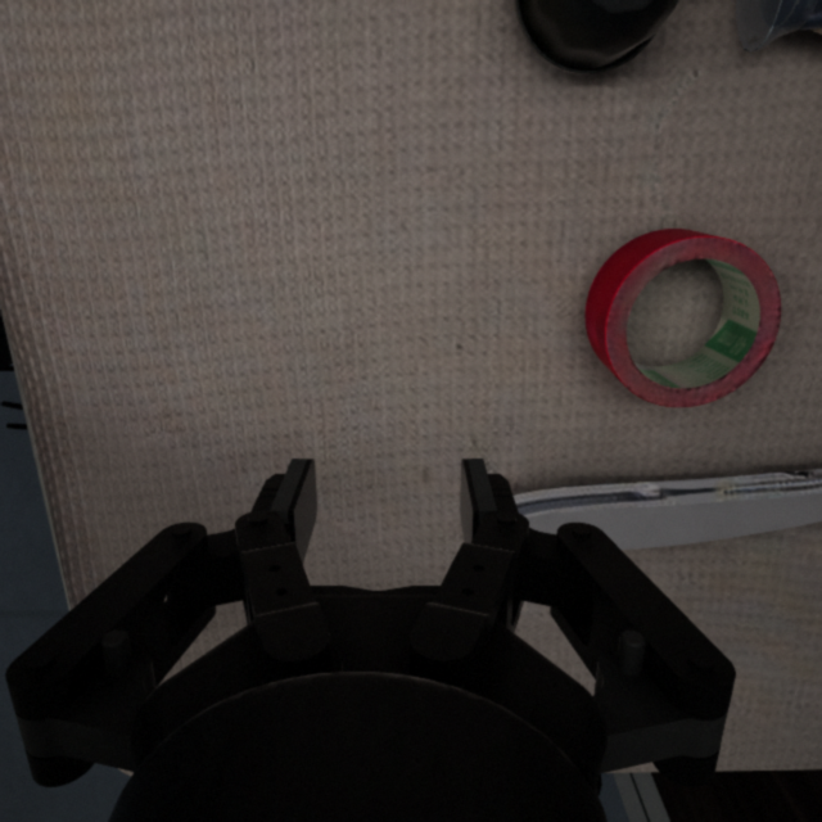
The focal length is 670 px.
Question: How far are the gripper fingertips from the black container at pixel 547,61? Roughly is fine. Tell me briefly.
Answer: 27 centimeters in a straight line.

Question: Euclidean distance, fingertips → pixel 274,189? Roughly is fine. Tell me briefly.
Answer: 25 centimeters, roughly.

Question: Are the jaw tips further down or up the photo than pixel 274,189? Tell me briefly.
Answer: The jaw tips are further down in the photo.

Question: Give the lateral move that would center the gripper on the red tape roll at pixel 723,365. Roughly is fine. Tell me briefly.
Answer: From here, 19 centimeters to the right.

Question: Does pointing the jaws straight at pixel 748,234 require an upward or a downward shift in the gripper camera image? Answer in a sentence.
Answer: Head up to aim at pixel 748,234.

